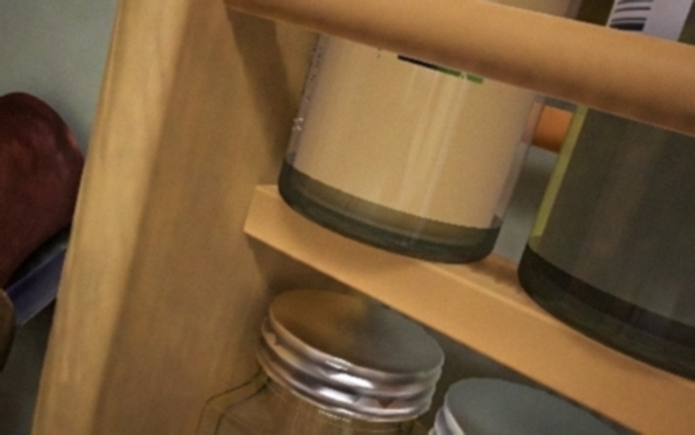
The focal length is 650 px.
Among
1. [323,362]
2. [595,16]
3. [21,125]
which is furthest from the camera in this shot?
[21,125]

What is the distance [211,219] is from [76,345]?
3.3 cm

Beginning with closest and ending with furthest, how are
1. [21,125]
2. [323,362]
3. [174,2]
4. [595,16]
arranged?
[174,2], [323,362], [595,16], [21,125]

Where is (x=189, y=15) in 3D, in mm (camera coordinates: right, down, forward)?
(-25, -32, 104)

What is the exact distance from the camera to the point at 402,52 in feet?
0.30

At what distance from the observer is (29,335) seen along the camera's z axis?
0.29 metres

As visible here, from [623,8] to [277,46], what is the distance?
0.06 meters

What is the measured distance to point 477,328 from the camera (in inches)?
4.28

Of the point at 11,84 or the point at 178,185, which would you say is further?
the point at 11,84

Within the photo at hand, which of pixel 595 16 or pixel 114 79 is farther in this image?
pixel 595 16

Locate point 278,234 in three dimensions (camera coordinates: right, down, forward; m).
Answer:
(-0.014, 0.003, 0.131)

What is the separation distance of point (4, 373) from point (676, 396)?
0.30m

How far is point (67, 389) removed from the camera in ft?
0.38

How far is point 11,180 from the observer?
0.940 ft

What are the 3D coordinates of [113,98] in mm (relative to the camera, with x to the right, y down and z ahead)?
(-38, -19, 106)

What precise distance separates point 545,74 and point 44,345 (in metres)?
0.27

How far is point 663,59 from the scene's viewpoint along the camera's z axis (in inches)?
2.84

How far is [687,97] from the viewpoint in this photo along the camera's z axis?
7.1cm

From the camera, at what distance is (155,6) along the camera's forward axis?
102mm

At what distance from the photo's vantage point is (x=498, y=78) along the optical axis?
0.09 metres

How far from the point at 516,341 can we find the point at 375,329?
0.05 m

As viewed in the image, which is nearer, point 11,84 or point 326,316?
point 326,316

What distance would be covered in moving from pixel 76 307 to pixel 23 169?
196 millimetres
